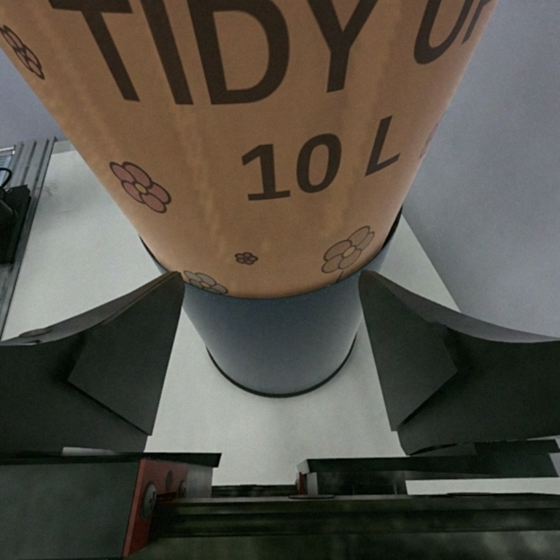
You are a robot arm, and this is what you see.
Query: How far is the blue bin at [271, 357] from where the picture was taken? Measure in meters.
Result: It's about 0.298 m away.
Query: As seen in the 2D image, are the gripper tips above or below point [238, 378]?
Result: In the 2D image, the gripper tips are above point [238, 378].
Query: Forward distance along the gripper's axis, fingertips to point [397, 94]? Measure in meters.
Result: 0.024 m from the fingertips.
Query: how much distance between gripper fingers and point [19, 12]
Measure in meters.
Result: I estimate 0.113 m.
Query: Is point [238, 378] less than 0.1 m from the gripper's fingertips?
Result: no
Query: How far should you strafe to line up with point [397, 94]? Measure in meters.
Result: Maybe 0.045 m to the right.
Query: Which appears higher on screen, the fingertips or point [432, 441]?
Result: In the photo, the fingertips appear higher than point [432, 441].
